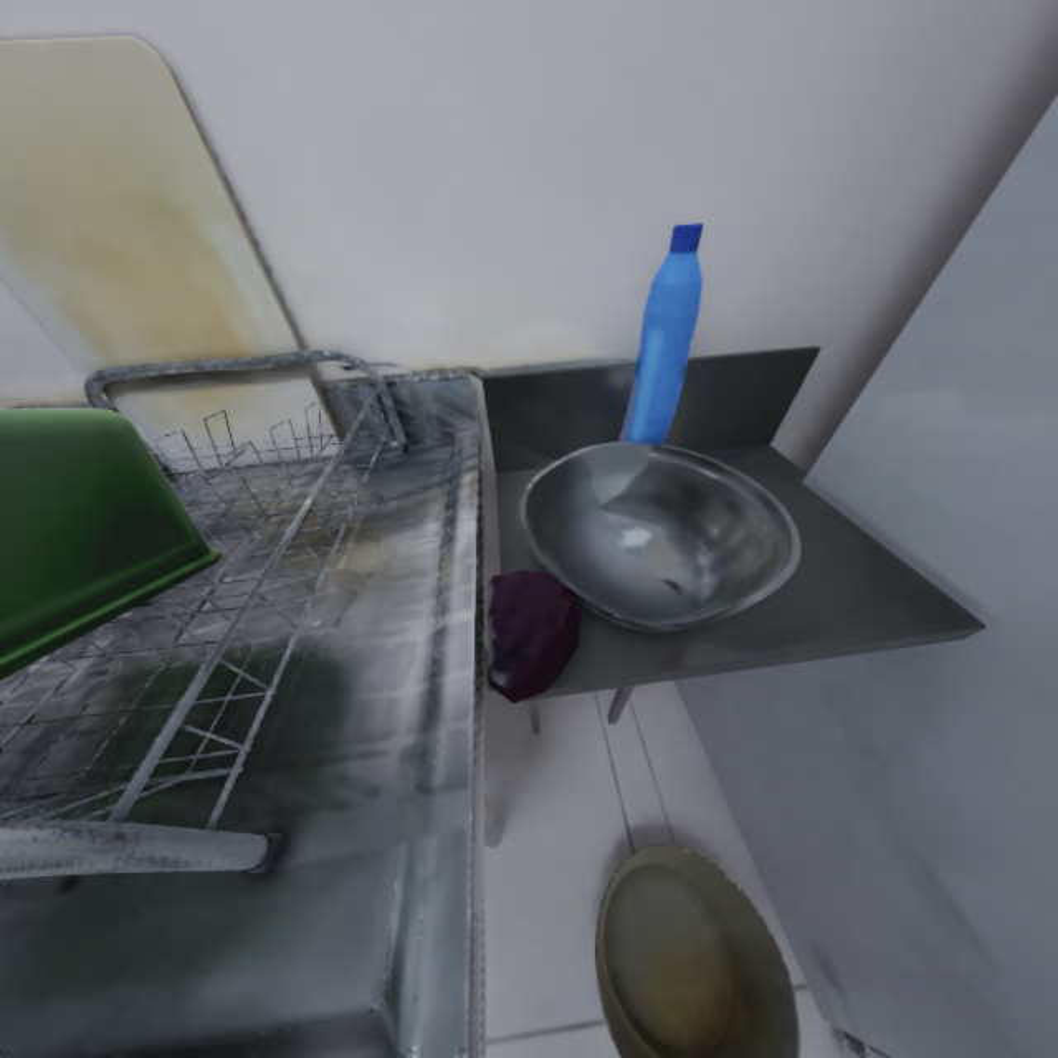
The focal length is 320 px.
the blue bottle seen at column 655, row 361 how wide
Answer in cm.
about 6.0 cm
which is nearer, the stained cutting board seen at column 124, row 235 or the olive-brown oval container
the stained cutting board
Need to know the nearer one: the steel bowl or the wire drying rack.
the wire drying rack
